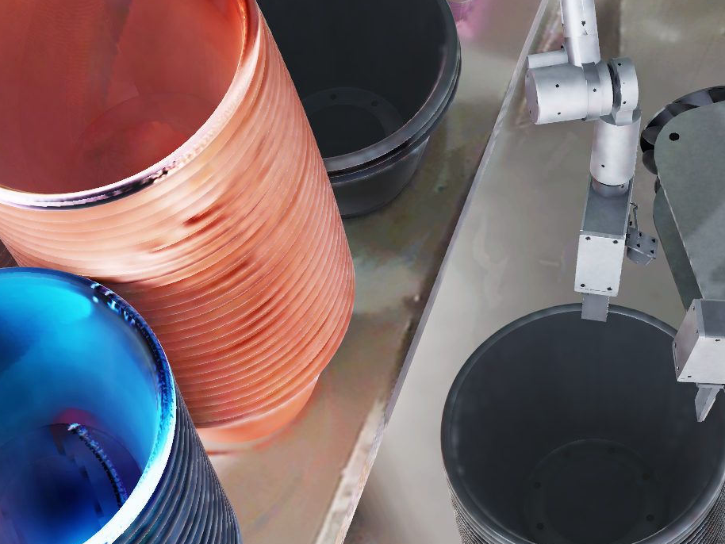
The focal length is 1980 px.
Q: Give me the range from the camera to the black pot at pixel (381, 186). In meters, please. Just the number.
A: 2.18
Q: Measure how far the black container at pixel (614, 457) and the spot at pixel (137, 511) are from each other. In meters, please. Just the number.
A: 0.80
Q: What depth does the camera see the black container at pixel (614, 457) at? In meters, please. Just the number.
A: 2.24
Q: Length of the straight line joining the black pot at pixel (381, 186) and the spot at pixel (608, 419)? In meters, please. Just the number.
A: 0.37
Q: Depth to the spot at pixel (515, 479), please. In meters, please. Just the number.
A: 2.23
